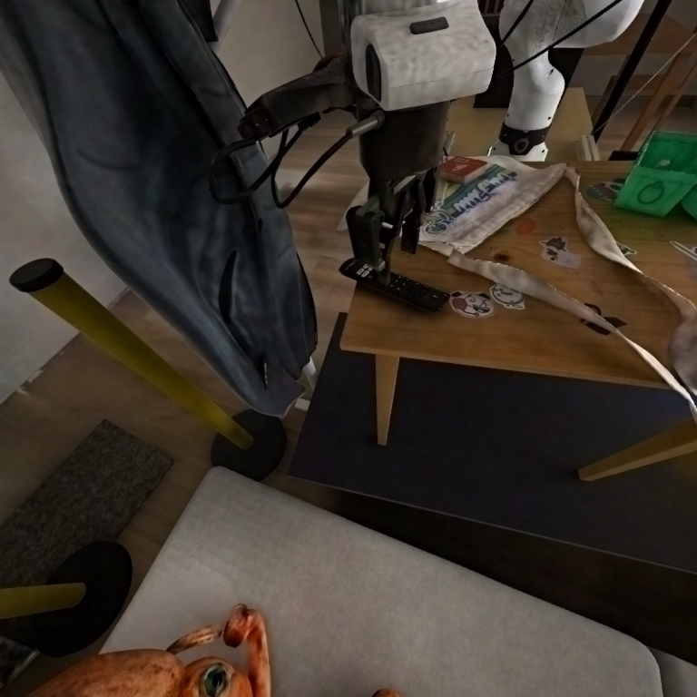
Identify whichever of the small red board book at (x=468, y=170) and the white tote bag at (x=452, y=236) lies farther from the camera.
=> the small red board book
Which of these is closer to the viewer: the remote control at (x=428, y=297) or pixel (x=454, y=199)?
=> the remote control at (x=428, y=297)
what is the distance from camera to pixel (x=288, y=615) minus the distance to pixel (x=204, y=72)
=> about 331 millimetres
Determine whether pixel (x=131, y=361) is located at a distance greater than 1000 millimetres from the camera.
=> no
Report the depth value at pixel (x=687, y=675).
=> about 510 millimetres
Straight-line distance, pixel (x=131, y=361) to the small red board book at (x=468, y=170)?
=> about 803 millimetres
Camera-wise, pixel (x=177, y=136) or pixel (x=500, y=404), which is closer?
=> pixel (x=177, y=136)
